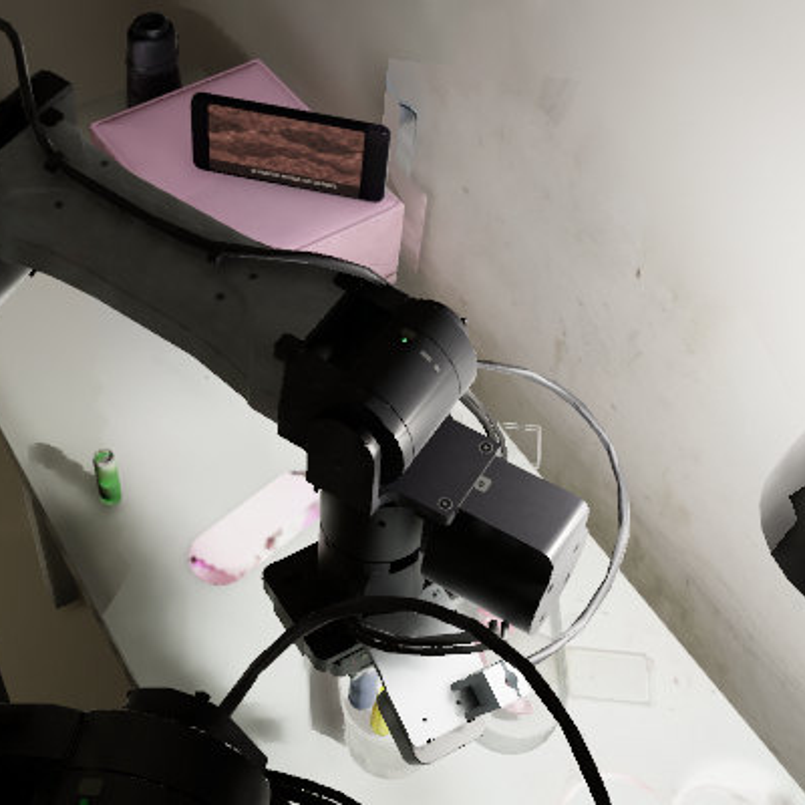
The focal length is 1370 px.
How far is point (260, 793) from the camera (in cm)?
34.4
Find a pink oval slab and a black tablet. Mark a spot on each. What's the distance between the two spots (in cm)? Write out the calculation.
Pink oval slab: pixel (272, 524), depth: about 103.5 cm
Black tablet: pixel (258, 141), depth: about 110.0 cm
Gap across the image: about 30.2 cm
Depth gap = 110.0 - 103.5 = 6.5 cm
Distance = sqrt(gap across the image^2 + depth gap^2) = sqrt(30.2^2 + 6.5^2) = 30.9 cm
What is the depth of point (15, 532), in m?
1.969
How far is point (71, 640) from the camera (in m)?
1.860
